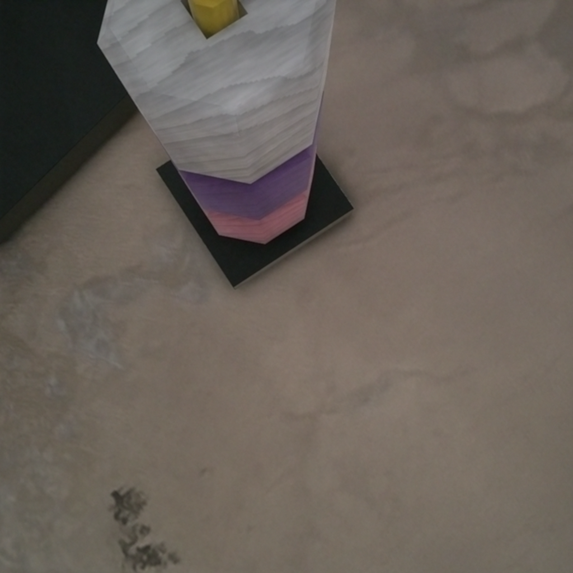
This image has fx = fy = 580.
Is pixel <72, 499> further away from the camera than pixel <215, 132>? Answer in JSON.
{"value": true}
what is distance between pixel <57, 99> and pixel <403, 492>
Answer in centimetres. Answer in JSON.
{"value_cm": 17.8}
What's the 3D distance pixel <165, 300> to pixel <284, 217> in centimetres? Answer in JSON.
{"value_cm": 5.8}
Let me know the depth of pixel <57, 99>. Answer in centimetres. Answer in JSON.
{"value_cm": 19.9}
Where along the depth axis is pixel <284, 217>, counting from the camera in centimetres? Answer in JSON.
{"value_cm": 17.7}
